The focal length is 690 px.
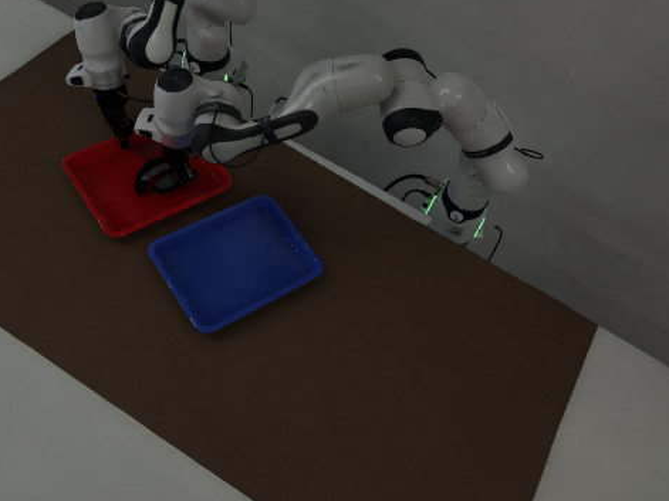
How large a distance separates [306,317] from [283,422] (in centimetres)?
24.6

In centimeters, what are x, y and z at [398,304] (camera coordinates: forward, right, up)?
(162.3, 15.0, -12.6)

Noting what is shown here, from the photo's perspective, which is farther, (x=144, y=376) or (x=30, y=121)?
(x=30, y=121)

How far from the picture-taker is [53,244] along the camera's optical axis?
60.26 inches

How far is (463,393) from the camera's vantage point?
1.533m

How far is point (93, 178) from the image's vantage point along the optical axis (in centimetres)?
163.7

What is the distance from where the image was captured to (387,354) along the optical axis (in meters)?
1.548

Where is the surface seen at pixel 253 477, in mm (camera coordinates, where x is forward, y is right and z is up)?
(1346, -156, -437)

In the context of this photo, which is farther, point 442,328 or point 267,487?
point 442,328

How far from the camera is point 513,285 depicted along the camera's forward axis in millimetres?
1709

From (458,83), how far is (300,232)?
53.0 centimetres

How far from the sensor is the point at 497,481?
1.442m

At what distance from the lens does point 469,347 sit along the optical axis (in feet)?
5.247

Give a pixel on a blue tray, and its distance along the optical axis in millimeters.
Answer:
(235, 277), 1575 millimeters

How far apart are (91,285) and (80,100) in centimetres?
55.3

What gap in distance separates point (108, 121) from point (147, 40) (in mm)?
287

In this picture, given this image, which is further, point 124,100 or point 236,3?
point 236,3

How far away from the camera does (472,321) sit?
1.638 meters
